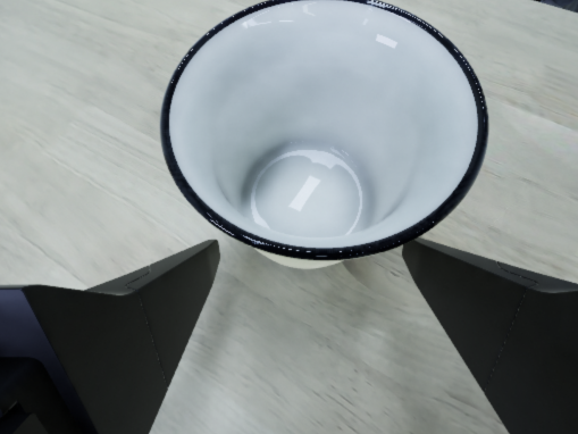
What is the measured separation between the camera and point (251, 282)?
0.137m

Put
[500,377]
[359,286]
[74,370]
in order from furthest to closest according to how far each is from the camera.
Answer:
1. [359,286]
2. [500,377]
3. [74,370]

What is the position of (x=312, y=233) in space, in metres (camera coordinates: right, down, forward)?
(0.014, 0.010, 0.135)

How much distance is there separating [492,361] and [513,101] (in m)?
0.195

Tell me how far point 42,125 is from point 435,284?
0.910 feet

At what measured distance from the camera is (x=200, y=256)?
89 millimetres

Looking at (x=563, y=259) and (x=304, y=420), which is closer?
(x=304, y=420)

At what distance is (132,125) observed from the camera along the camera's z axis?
0.570 ft

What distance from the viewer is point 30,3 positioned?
220 mm

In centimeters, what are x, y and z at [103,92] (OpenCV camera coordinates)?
(-15.0, -10.0, 18.4)

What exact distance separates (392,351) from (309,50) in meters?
0.151

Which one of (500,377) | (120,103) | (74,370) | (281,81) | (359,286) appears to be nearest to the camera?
(74,370)

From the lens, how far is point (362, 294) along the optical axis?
13.4 centimetres

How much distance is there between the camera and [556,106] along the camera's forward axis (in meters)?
0.172

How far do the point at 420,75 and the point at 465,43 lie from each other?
17.1cm

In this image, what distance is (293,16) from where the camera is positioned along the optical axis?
0.087m

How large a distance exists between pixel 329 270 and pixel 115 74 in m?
0.232

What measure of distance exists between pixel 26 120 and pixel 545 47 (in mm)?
412

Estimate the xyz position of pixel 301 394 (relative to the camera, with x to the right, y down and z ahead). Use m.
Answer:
(0.006, 0.092, 0.119)

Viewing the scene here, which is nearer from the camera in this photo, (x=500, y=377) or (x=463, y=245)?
(x=500, y=377)

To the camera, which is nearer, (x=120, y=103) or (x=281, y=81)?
(x=281, y=81)

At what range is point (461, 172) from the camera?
0.063 metres

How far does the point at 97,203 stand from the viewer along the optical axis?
0.505ft
